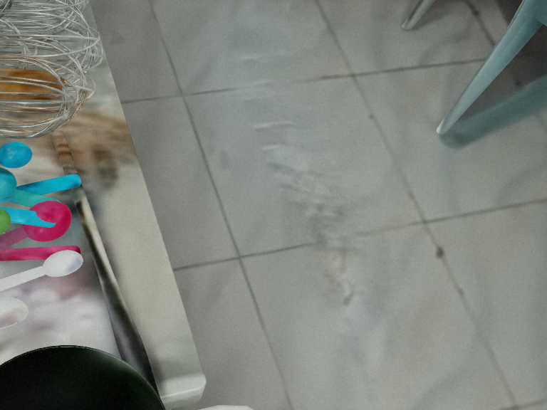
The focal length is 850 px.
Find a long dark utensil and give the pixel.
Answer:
(119, 317)

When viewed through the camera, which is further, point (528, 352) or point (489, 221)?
point (489, 221)

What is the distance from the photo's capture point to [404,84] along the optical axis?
1.92m

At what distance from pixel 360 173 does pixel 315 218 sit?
0.526 feet

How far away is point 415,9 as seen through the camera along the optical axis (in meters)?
1.98

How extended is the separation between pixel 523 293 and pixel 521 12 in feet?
1.76

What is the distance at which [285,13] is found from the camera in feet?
6.47

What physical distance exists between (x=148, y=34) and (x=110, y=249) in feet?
4.06

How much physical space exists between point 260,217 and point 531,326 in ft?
1.83

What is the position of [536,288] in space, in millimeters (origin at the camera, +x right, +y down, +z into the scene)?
(517, 165, 1673)

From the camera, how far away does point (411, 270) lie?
163.6cm

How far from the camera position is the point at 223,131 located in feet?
5.69

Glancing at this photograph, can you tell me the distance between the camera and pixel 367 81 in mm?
1901

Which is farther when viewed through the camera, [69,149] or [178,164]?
[178,164]

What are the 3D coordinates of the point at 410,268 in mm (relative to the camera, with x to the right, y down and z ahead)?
(265, 123, 1638)

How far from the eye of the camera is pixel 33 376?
20.57 inches

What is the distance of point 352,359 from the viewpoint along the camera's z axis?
150.3 centimetres

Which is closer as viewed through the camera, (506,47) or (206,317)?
(206,317)
